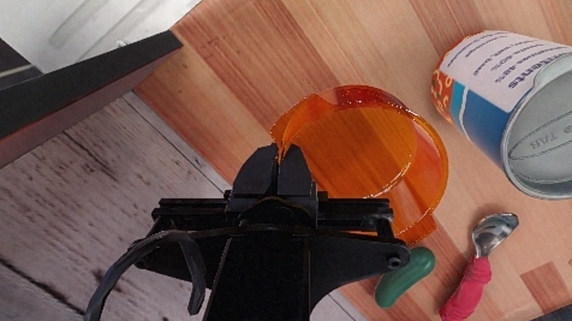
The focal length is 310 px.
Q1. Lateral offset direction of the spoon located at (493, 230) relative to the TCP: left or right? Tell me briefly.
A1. right

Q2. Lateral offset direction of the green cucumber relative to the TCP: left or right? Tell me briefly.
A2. right

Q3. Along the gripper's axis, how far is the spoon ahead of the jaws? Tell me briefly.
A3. Still 45 millimetres.

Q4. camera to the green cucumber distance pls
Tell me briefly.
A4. Around 241 millimetres.

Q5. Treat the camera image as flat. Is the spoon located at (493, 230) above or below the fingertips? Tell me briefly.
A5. The spoon located at (493, 230) appears below the fingertips in the camera image.

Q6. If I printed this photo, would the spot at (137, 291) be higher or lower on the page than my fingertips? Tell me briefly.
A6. In the photo, the spot at (137, 291) appears lower than the fingertips.

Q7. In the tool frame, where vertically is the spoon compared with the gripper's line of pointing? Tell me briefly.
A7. Roughly 90 millimetres down.

